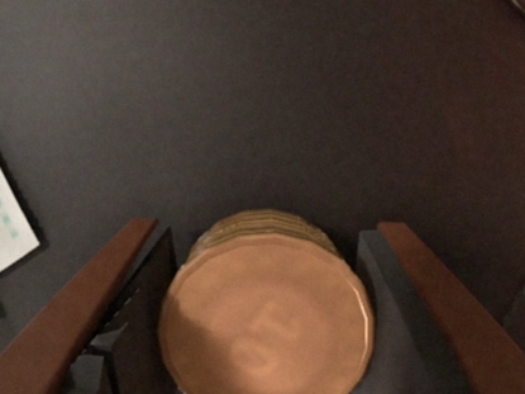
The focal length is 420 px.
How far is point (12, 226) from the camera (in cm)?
7.3
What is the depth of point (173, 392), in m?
0.060
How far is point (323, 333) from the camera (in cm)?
4.9
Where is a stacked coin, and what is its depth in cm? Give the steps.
Location: (230, 341)
Edges: (157, 329), (374, 329)
Size in the image = 374 - 157 = 217 px
True size ≈ 2.6 cm
Distance from the camera = focal length · true size / size in the image = 420 · 2.6 / 217 = 5.0 cm
